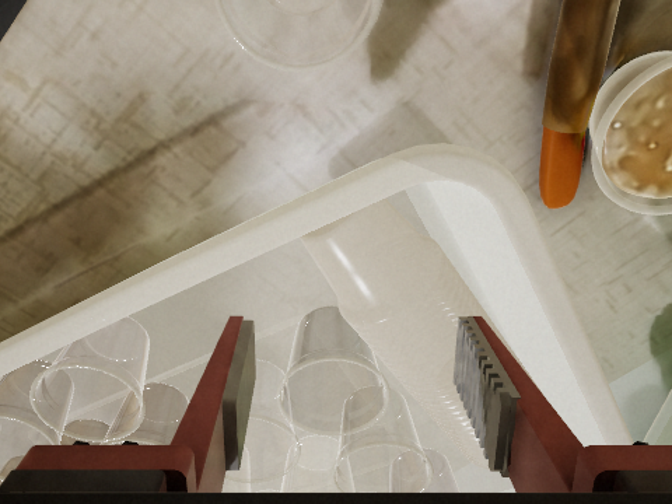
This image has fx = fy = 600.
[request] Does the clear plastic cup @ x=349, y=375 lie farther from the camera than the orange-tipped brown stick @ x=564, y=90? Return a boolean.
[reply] True
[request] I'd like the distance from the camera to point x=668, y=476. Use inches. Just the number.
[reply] 4
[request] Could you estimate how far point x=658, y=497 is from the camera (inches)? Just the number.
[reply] 3
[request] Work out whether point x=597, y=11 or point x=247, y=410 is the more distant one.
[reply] point x=597, y=11
